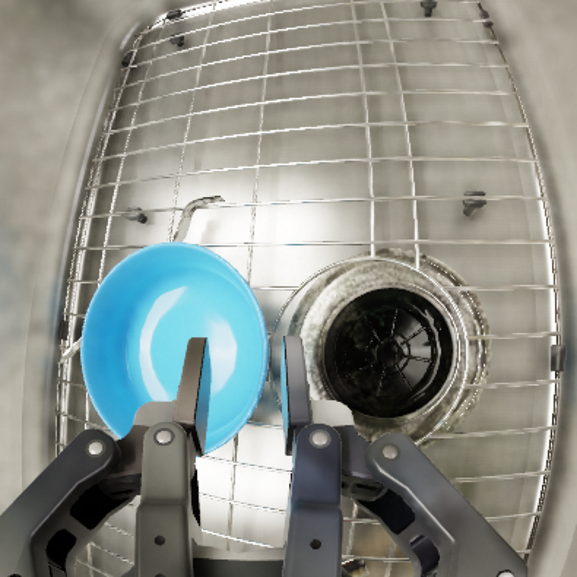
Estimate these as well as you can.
Input: What vertical jog, in the end effector's frame, puts the fingertips in line with the utensil located at column 192, row 205? Answer in a sentence.
Output: The utensil located at column 192, row 205 is 0.7 cm up.
Input: How far does the arm still need to advance before the fingertips are even with the sink grid rack located at column 478, row 196? Tell me briefly.
Output: About 8.5 cm, forward only.
Input: what in-plane offset gets the end effector aligned with the sink grid rack located at column 478, row 196 in the wrist cam view
Tell me briefly.
Output: 13.6 cm right and 3.2 cm up, roughly.
